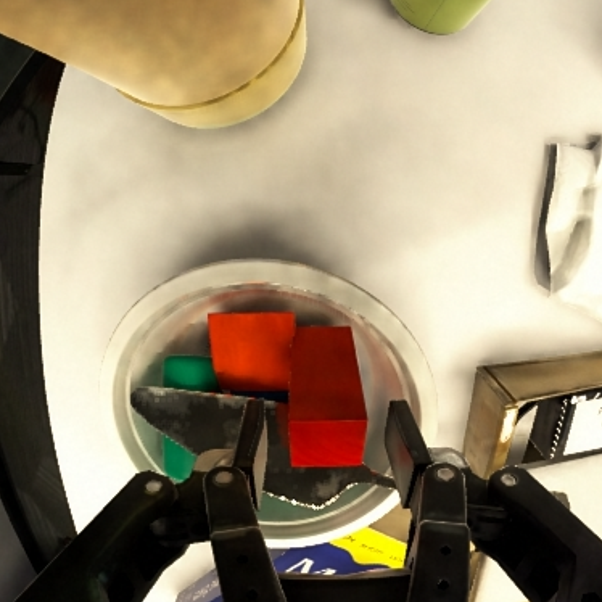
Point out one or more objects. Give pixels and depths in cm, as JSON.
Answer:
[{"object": "tall red block", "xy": [335, 437], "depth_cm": 13.2}, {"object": "orange block", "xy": [248, 362], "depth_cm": 17.6}, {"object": "green block", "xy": [177, 367], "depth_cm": 17.0}, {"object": "crumpled white tissue", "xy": [597, 189], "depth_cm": 16.2}]

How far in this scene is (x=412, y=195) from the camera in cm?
18.4

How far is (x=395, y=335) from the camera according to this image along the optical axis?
141 millimetres

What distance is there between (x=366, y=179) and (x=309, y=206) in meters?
0.032

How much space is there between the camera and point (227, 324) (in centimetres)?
17.0

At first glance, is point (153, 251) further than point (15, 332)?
No

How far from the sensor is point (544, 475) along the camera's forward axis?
0.593 ft

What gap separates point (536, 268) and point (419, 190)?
8.6 cm

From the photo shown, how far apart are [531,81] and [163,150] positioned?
21.2cm

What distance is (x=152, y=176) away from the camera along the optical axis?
0.186 metres

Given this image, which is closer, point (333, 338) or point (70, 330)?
point (333, 338)

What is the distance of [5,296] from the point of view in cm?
104.4

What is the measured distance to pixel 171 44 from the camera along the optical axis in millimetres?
77

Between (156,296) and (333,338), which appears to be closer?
(156,296)

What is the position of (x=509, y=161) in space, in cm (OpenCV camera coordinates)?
(11.5, -7.6, 17.6)

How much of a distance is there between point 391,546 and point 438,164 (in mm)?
222

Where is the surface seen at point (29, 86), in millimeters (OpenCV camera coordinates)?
(-878, -677, 855)

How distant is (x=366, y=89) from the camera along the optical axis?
171 mm
